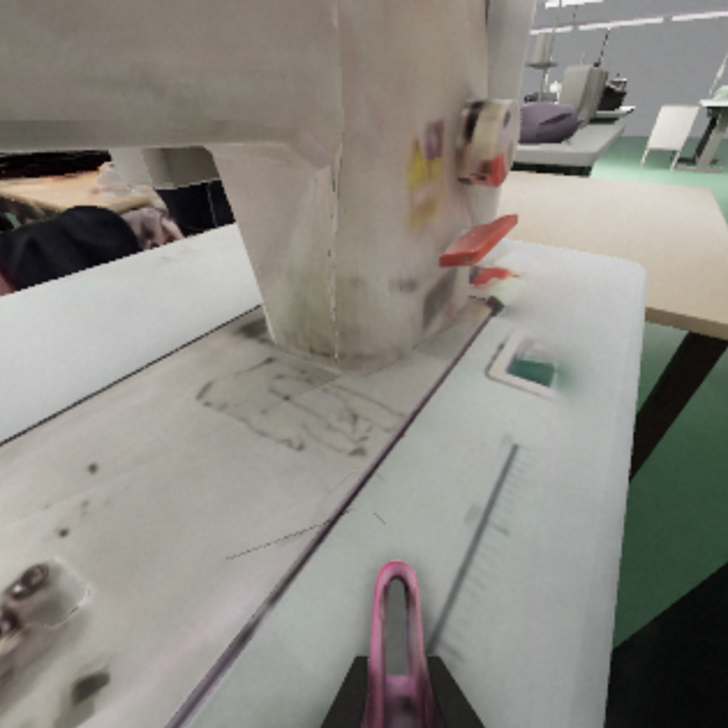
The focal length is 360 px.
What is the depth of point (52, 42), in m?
0.070
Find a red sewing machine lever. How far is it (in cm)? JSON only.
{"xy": [479, 250], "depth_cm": 19.2}
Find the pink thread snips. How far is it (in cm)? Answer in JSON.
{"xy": [387, 710], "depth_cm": 10.4}
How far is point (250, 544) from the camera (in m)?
0.150
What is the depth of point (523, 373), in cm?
24.0
